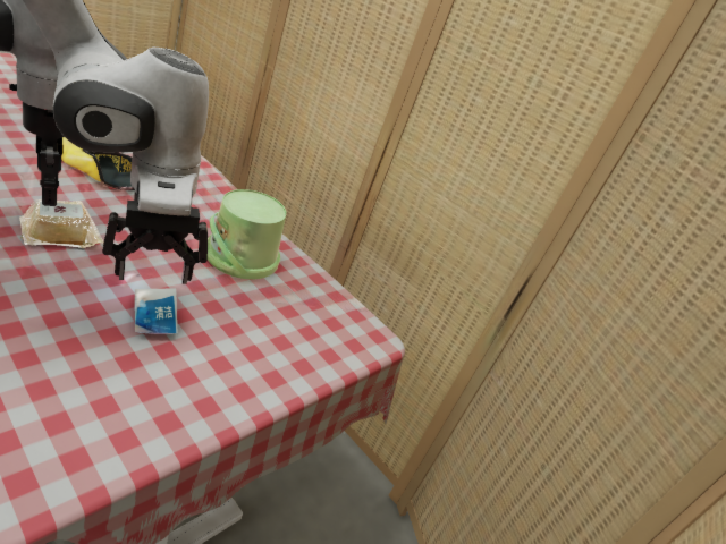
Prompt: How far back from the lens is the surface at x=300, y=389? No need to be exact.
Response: 85 centimeters, roughly.

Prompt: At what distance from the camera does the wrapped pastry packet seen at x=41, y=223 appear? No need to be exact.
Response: Maybe 90 centimeters.

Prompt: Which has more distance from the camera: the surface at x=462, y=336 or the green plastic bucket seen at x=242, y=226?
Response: The surface at x=462, y=336, I'd say.

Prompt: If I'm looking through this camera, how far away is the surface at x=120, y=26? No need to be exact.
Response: Looks like 172 centimeters.

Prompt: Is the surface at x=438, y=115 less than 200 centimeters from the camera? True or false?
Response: True.

